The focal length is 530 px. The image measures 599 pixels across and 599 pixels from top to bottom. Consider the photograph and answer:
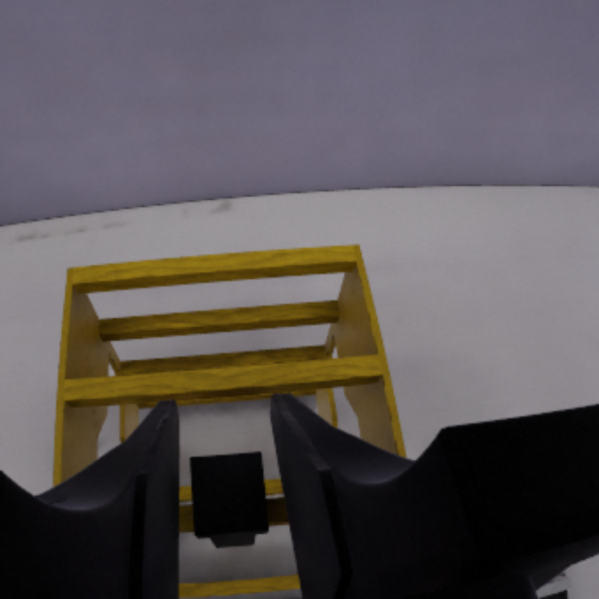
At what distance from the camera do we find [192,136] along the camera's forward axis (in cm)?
33.9

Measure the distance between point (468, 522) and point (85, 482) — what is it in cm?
6.7

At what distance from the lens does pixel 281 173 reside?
0.39 m

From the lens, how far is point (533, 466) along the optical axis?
0.126 ft

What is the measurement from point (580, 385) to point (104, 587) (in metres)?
0.40

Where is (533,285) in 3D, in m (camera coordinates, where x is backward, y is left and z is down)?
(-0.405, -0.191, -0.013)

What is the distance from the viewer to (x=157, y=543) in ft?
0.29

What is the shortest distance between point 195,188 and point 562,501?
0.38 meters

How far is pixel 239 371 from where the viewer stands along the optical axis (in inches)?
6.99

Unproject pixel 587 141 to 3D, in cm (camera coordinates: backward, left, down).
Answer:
(-39.7, -24.8, -13.5)

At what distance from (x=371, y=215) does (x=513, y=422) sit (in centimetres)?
38.4

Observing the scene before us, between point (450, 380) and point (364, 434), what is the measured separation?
17.4cm

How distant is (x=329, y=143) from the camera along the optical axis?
0.37 metres

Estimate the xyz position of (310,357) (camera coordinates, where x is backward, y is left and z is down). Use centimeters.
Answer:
(-28.0, -0.6, 3.1)

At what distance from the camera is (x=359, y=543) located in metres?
0.07

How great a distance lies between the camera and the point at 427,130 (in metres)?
0.37

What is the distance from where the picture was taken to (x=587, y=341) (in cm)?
38.9
